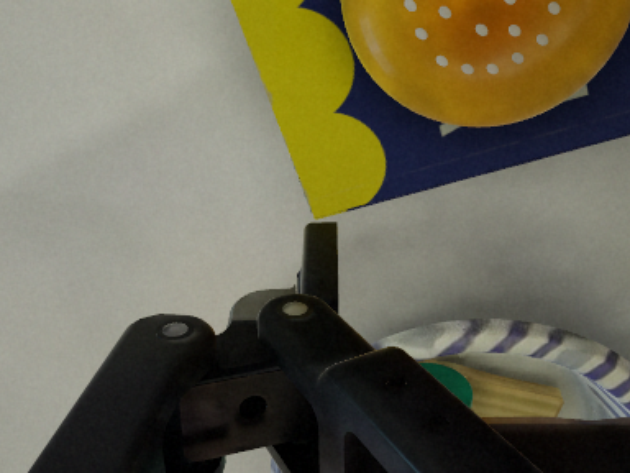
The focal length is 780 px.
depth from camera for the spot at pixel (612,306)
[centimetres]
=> About 28.9 centimetres.
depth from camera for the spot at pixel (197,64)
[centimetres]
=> About 25.3 centimetres.
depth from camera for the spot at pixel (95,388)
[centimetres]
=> About 10.3 centimetres.
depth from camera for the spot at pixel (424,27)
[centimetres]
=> About 17.9 centimetres.
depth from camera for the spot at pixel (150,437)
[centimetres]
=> About 9.7 centimetres.
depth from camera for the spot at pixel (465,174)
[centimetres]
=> About 22.1 centimetres.
